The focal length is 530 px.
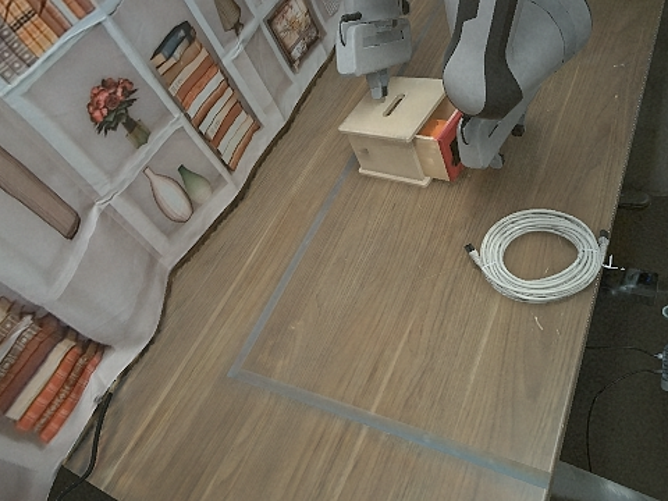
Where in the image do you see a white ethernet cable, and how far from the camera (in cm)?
(517,285), 69.9 cm

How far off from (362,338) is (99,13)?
622 millimetres

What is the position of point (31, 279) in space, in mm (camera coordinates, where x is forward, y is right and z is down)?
(729, -412, 39)

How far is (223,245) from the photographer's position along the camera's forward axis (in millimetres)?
1020

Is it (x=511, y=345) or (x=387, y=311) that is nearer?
(x=511, y=345)

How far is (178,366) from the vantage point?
864 millimetres

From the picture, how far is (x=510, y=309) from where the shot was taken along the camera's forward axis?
0.70m

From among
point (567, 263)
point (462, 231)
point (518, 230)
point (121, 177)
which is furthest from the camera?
point (121, 177)

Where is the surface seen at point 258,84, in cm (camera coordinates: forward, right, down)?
(109.2, -15.5, -34.0)

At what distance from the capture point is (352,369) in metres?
0.74

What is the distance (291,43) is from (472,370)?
0.85 meters

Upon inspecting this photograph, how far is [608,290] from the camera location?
5.109ft

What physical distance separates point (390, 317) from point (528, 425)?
0.780ft

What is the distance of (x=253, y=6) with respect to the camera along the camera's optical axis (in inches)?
43.13

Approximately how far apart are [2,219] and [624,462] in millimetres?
1412

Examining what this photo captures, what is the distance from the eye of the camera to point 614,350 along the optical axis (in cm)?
148.5

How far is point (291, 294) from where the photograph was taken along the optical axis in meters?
0.87

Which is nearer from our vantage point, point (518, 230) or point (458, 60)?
point (458, 60)
